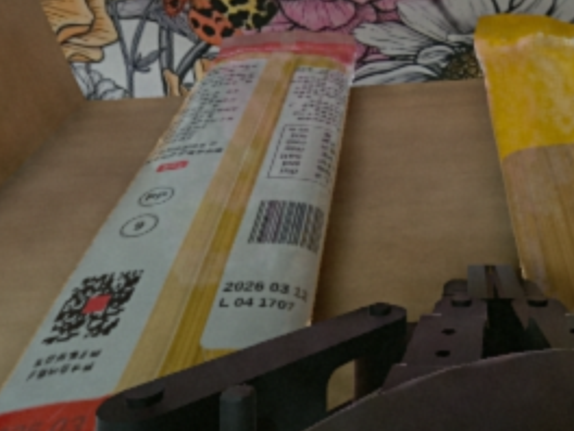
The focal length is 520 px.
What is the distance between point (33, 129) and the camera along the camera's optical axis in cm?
30.3

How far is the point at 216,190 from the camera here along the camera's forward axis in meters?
0.218

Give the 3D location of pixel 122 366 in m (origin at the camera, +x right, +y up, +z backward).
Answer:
(-0.037, -0.037, -0.168)

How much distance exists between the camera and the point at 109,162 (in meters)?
0.284

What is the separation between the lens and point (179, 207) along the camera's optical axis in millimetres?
214

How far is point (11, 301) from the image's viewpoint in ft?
0.743

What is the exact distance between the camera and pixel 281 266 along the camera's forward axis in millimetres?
184

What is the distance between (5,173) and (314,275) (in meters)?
0.168

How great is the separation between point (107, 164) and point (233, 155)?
0.076 m

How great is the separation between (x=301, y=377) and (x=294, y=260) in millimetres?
86

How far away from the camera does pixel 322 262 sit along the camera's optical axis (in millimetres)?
204

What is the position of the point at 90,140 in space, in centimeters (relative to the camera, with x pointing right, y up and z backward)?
(-8.8, 4.2, -30.3)

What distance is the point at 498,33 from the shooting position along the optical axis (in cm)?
29.2

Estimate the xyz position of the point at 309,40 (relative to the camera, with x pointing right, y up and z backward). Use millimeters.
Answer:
(17, 110, -324)

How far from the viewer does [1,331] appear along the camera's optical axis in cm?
21.7
